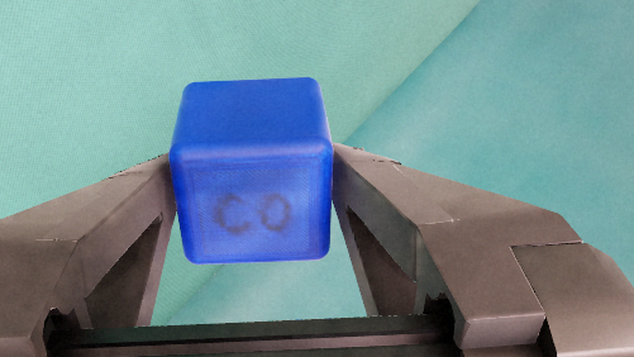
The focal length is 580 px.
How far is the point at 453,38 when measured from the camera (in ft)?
1.78

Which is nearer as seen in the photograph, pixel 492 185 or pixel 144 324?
pixel 144 324

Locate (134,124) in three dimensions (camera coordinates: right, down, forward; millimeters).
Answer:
(-102, -30, 319)

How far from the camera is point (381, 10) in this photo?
45.3 centimetres

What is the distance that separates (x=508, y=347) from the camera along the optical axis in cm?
8.7

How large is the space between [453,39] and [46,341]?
1.660 ft

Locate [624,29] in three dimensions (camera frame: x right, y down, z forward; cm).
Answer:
(26.5, -12.9, 54.0)

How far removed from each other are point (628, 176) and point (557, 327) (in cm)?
41.8

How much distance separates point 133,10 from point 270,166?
7.42 inches

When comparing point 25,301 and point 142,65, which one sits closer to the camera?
point 25,301

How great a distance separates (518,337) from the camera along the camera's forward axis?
8.6 centimetres

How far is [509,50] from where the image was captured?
53.9 centimetres

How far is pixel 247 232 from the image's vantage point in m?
0.15

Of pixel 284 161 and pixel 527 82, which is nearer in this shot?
pixel 284 161

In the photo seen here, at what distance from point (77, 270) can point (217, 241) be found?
0.06 metres

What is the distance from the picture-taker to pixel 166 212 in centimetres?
15.0

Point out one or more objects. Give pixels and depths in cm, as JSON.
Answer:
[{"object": "blue block", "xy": [222, 165], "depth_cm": 13.9}]

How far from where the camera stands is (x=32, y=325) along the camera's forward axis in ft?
0.26
